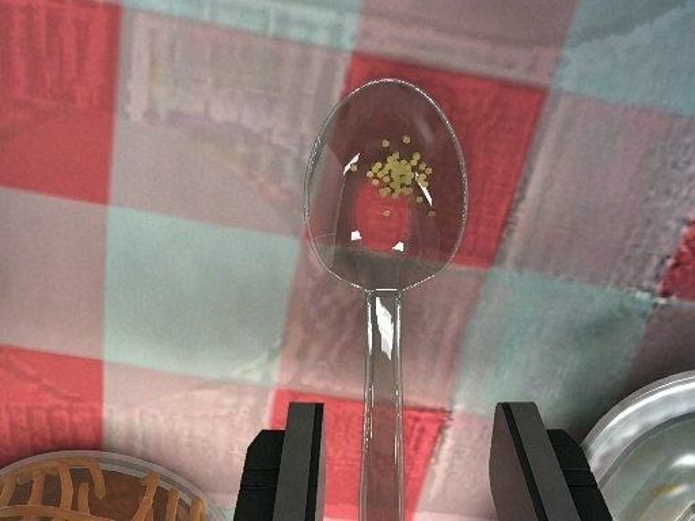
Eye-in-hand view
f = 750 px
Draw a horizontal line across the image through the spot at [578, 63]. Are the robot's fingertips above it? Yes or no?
No
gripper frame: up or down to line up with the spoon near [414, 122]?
Up
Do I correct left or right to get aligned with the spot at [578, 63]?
Right
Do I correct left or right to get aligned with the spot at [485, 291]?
Right
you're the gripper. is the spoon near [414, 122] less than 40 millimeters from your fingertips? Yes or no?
No
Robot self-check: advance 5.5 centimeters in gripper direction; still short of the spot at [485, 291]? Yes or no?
No
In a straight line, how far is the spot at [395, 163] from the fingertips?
5.8 centimeters
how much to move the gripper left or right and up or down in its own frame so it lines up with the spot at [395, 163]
Left 0.3 centimeters / up 4.8 centimeters
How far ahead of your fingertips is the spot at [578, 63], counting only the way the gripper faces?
3.4 centimeters
